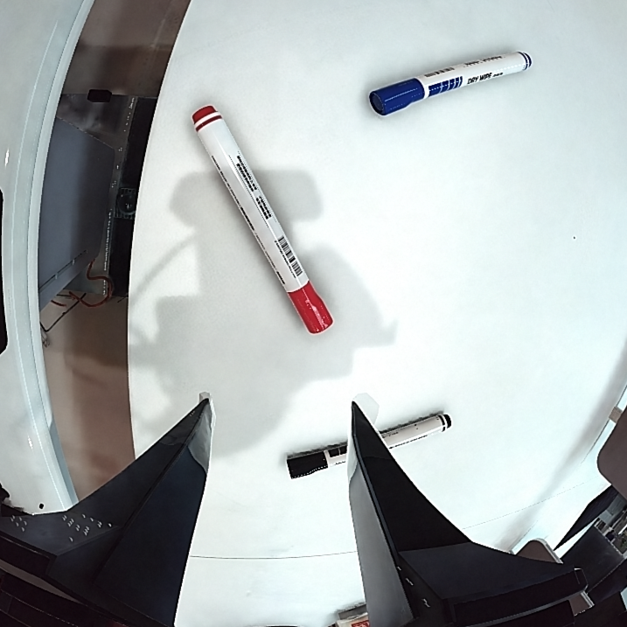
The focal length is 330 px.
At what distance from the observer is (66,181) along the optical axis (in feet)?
1.295

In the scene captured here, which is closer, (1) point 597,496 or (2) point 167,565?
(2) point 167,565

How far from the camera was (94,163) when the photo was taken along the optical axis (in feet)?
1.629

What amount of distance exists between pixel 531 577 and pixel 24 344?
0.944ft

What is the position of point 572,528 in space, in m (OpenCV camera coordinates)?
(0.792, 0.657, 0.651)

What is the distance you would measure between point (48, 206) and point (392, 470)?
20.75 inches

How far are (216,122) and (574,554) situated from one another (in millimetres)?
2022

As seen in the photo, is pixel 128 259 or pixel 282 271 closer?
pixel 282 271

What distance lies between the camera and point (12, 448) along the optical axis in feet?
0.636

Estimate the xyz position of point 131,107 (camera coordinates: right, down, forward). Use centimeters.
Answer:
(-42.1, -47.8, 59.1)

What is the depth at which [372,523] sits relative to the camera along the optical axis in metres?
0.064

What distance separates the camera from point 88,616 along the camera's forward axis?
0.034m

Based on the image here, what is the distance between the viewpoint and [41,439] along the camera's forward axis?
0.207m

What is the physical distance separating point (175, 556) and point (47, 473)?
10.61 inches

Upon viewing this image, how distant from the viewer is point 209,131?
146 mm

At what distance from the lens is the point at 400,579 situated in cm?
4.5

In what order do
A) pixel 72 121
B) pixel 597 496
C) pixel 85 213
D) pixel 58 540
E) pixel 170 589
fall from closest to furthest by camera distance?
pixel 58 540, pixel 170 589, pixel 85 213, pixel 72 121, pixel 597 496
